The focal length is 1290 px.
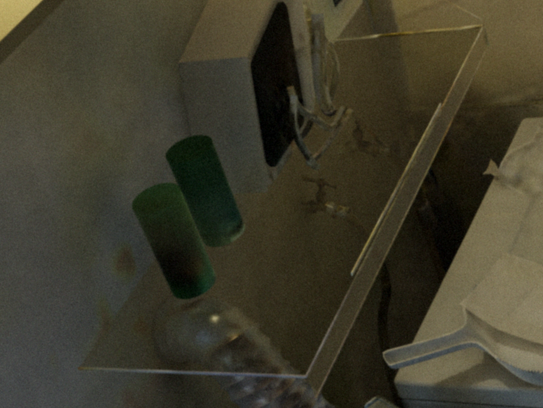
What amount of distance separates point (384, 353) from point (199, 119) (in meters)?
0.424

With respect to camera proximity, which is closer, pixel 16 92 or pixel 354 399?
pixel 16 92

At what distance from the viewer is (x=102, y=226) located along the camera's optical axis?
1.673 metres

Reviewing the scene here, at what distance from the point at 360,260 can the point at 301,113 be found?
0.308m

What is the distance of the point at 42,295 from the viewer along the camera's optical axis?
5.126 feet

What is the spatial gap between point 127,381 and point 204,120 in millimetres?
388

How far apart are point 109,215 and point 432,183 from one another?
0.944m

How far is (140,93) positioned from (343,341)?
460 mm

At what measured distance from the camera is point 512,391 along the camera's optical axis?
68.36 inches

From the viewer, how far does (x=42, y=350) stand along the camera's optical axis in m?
1.558

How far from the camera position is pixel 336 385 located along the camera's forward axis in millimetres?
2266

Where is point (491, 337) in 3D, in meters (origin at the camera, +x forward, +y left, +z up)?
(1.824, -0.314, -0.191)

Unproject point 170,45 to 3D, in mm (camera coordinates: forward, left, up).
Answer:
(1825, 143, 223)

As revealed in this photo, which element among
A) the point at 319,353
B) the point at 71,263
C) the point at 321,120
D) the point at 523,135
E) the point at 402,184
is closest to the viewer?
the point at 319,353

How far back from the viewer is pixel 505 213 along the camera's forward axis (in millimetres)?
2072

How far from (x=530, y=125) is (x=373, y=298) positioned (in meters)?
0.440

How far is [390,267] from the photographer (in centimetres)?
248.9

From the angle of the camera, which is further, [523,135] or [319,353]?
[523,135]

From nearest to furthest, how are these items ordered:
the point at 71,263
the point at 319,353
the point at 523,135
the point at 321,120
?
1. the point at 319,353
2. the point at 71,263
3. the point at 321,120
4. the point at 523,135

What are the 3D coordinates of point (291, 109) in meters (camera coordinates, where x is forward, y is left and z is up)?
(1.769, -0.028, 0.130)

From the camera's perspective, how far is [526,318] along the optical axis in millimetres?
1813

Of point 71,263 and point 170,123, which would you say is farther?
point 170,123

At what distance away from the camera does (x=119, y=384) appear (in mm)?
1695
